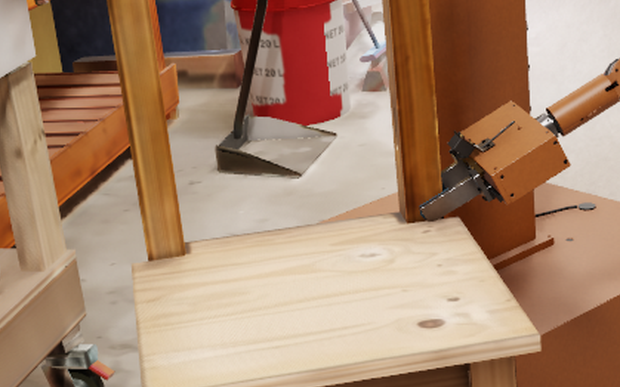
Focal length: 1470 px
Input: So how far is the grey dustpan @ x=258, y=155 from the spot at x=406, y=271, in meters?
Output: I'd say 1.98m.
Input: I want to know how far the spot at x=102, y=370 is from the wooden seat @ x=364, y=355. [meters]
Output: 1.04m
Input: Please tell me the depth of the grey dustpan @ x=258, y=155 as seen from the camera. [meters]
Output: About 3.55m from the camera.
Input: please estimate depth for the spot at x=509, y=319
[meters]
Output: Roughly 1.44m.
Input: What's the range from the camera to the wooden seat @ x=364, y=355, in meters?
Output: Roughly 1.40m from the viewpoint.
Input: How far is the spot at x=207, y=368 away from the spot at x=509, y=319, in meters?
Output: That's roughly 0.30m.
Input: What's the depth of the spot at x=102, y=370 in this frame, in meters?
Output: Depth: 2.36m.
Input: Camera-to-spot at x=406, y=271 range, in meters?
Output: That's 1.58m.
